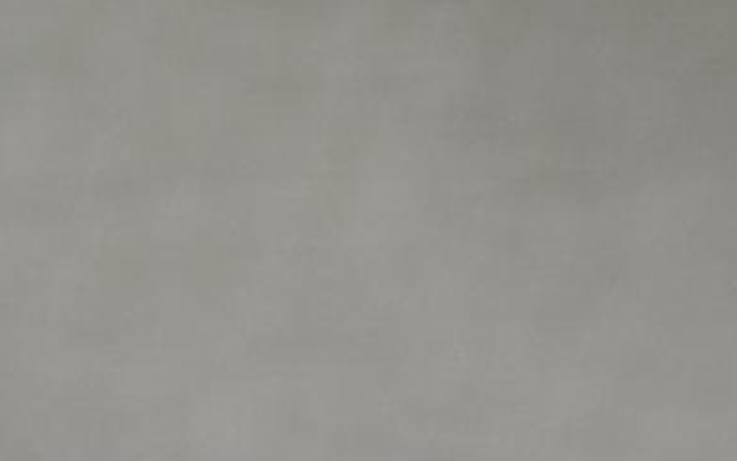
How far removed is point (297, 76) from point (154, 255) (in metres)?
0.048

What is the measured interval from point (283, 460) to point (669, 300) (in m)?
0.086

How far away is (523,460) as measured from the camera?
9.21 inches

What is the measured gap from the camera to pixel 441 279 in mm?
232

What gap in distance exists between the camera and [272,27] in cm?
23.0

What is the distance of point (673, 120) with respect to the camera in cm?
22.0

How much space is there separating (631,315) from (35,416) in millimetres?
128

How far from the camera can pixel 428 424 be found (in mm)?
236

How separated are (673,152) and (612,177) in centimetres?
1.3

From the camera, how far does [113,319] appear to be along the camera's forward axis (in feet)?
0.799

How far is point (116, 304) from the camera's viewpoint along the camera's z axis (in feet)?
0.797

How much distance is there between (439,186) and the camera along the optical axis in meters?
0.229

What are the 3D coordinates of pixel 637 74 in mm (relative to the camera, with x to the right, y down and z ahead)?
(52, -30, 220)

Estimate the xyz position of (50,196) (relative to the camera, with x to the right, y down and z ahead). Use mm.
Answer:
(-67, -7, 242)

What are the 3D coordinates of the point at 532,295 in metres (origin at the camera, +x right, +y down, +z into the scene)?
(0.033, 0.013, 0.229)

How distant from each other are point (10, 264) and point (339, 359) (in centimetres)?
7.4

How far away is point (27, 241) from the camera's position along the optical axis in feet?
0.801
